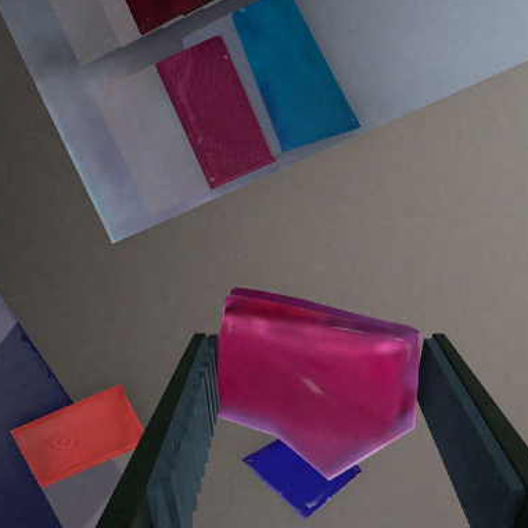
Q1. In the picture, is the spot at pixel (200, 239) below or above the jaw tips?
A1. above

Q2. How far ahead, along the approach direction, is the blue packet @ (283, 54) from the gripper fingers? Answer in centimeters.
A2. 8.9 cm

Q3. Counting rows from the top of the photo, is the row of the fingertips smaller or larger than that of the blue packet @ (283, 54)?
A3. larger

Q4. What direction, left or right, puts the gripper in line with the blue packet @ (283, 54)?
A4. left

